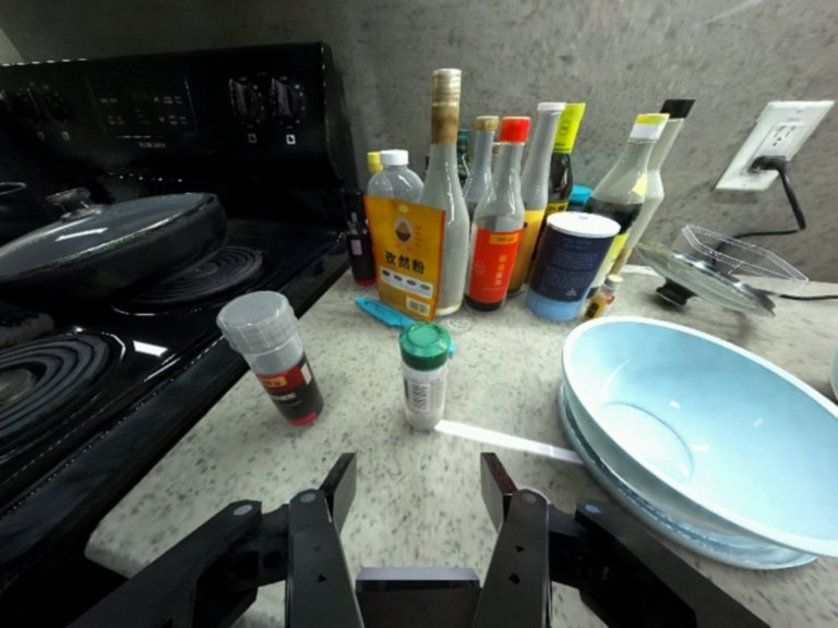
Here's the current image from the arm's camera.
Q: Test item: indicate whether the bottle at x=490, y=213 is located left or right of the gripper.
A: The side of the gripper that the bottle at x=490, y=213 is on is the right.
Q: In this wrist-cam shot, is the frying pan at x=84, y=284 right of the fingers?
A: No.
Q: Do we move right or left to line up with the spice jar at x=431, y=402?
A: With the gripper as reference, the spice jar at x=431, y=402 sits to the right.
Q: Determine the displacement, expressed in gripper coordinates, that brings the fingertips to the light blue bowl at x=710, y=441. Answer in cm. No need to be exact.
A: The fingertips will meet the light blue bowl at x=710, y=441 after a gripper-frame move of 26 centimeters right, 2 centimeters down and 9 centimeters forward.
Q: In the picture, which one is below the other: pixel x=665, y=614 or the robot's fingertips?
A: In the picture, pixel x=665, y=614 is below the robot's fingertips.
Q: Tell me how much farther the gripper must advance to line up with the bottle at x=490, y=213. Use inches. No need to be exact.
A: The approach-axis offset between the TCP and the bottle at x=490, y=213 is 6 inches.
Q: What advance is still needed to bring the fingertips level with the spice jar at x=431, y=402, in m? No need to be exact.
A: Only counting the approach direction, the spice jar at x=431, y=402 is forward of the fingertip plane by 0.08 meters.
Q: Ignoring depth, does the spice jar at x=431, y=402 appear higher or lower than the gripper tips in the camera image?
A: The spice jar at x=431, y=402 is higher in the camera image.
